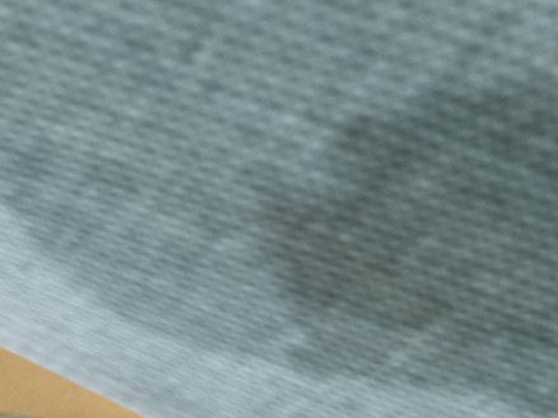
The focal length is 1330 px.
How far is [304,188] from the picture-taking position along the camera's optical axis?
12.1cm

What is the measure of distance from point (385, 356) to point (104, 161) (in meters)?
0.039

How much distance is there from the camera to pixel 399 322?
13.6 cm

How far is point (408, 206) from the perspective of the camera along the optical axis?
120mm

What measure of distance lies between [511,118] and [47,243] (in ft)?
0.181

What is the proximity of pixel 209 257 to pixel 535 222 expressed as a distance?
0.111 ft

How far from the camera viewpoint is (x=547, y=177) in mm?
114

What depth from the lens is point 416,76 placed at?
0.107 m

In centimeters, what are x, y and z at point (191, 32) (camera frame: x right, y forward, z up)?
(-0.7, 10.7, 1.4)

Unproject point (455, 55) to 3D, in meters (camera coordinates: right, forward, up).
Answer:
(0.014, 0.105, 0.012)

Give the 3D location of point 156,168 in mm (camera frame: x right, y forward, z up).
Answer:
(-11, 123, 4)

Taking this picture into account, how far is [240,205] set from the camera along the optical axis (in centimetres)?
12.5

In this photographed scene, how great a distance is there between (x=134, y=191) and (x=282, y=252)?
16mm

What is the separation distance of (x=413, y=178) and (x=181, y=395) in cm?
6.5

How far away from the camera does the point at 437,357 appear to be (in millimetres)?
140

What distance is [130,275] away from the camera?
14.2cm

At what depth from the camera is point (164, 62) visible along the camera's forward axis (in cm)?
11.1
